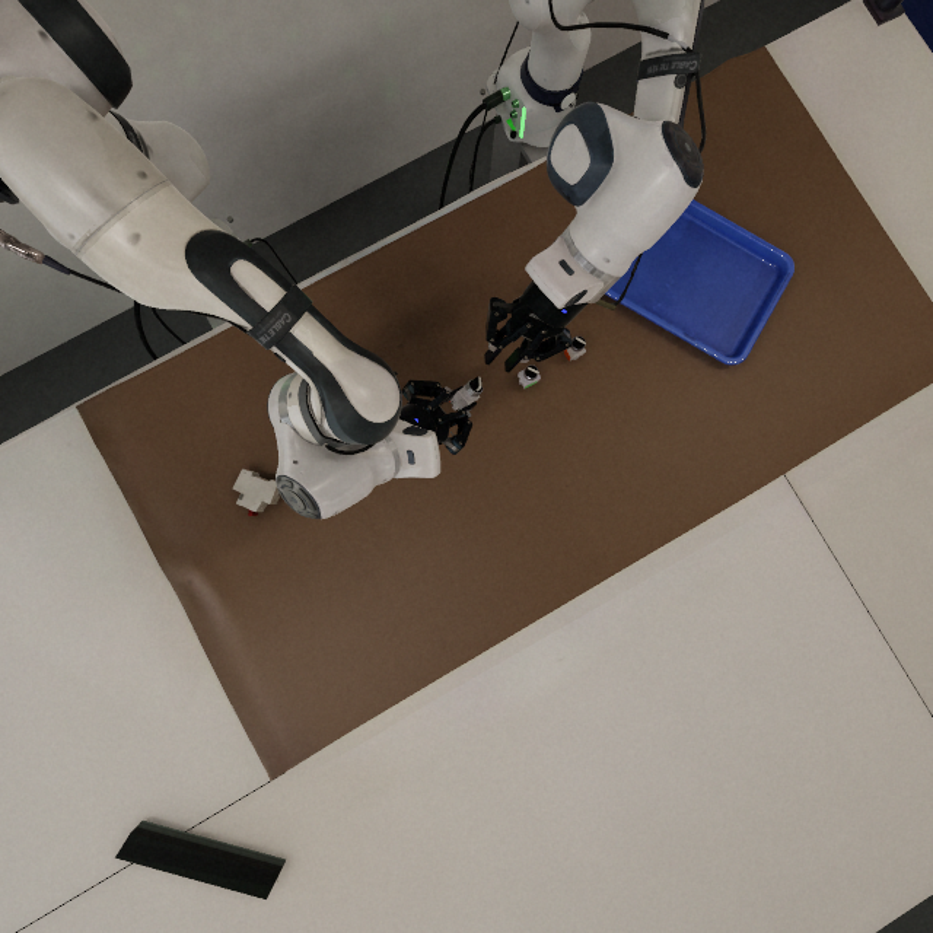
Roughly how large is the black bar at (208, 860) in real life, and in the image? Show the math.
Real span ≈ 27.4 cm
Edge pixels: (126, 838), (276, 879)
Span in the image = √((276 - 126)² + (879 - 838)²) = 156 px
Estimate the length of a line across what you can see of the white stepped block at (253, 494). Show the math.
Real span ≈ 7.9 cm
Edge pixels: (234, 484), (273, 504)
Span in the image = √((273 - 234)² + (504 - 484)²) = 44 px
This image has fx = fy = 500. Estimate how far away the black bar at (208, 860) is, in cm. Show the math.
Distance from the camera = focal length × real span / span in the image = 500 × 27.4 / 156 = 87.8 cm
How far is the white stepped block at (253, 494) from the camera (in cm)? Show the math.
Distance from the camera = focal length × real span / span in the image = 500 × 7.9 / 44 = 89.8 cm
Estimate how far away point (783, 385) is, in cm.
100.2
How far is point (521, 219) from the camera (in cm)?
101.8
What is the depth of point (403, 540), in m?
0.961
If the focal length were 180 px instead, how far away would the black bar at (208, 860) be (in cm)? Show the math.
Distance from the camera = focal length × real span / span in the image = 180 × 27.4 / 156 = 31.6 cm
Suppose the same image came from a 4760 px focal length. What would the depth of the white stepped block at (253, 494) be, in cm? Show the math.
Distance from the camera = focal length × real span / span in the image = 4760 × 7.9 / 44 = 854.6 cm
